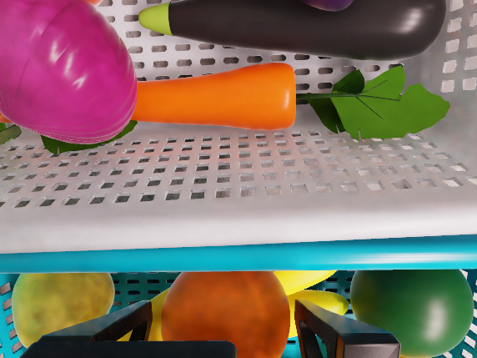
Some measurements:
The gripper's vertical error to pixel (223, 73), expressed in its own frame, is 0.128m up.
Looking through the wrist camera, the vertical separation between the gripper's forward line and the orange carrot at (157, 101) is 0.114m up.
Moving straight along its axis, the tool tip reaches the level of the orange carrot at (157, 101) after 0.024m.
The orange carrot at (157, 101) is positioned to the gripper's left.
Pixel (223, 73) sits 0.130m from the gripper's fingertips.
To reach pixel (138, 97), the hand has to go left.
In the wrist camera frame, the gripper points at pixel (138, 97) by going up.
